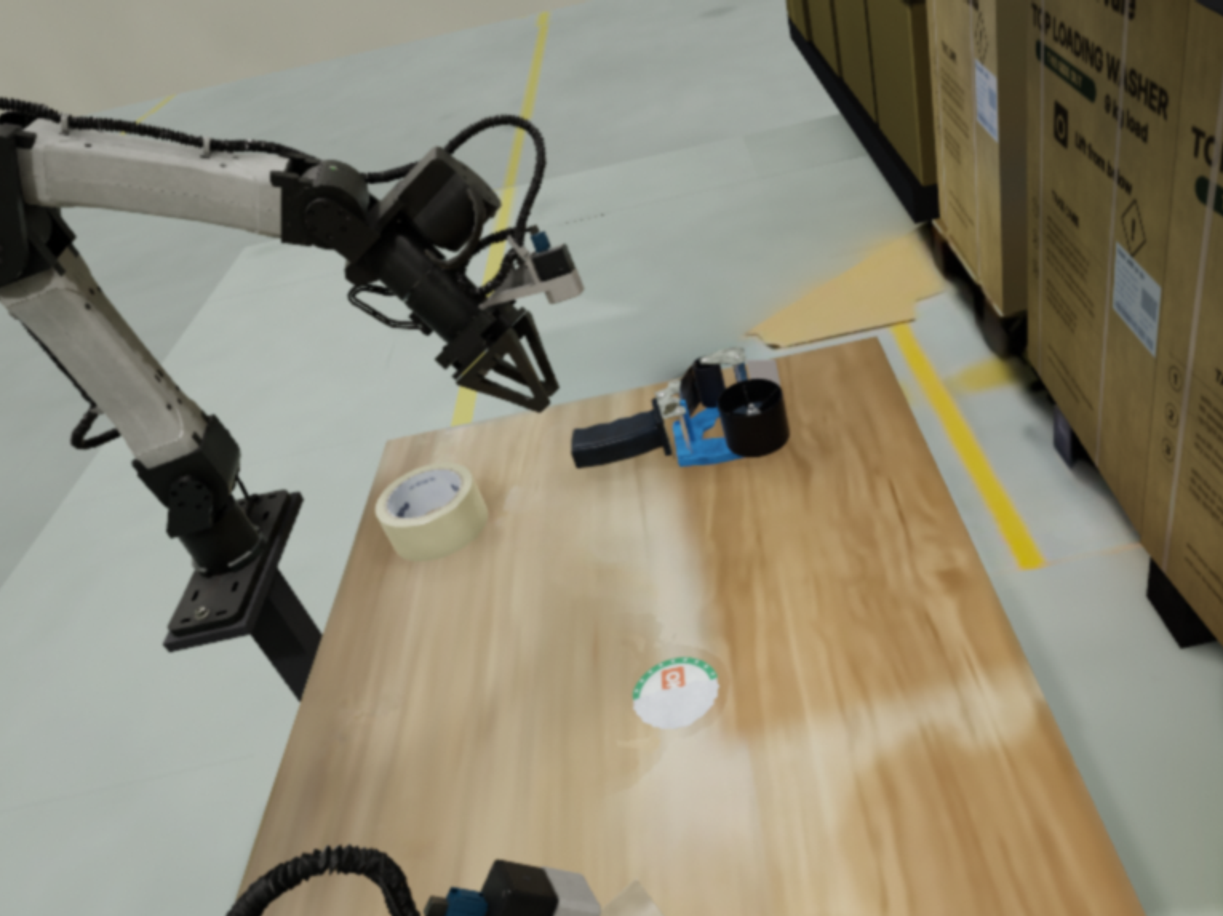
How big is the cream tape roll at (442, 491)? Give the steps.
Actual size ~ 9.8 cm
Edge pixels: (387, 535), (477, 489)
Size in pixels = sqrt((477 - 387)**2 + (535 - 489)**2) = 101 px
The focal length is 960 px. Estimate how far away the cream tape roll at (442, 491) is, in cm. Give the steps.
Depth = focal length * actual size / size in pixels = 960 * 9.8 / 101 = 93.1 cm
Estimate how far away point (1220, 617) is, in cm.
146.4
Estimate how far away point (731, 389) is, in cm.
101.1
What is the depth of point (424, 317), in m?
0.866
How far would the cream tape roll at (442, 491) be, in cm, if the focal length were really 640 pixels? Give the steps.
Depth = focal length * actual size / size in pixels = 640 * 9.8 / 101 = 62.1 cm
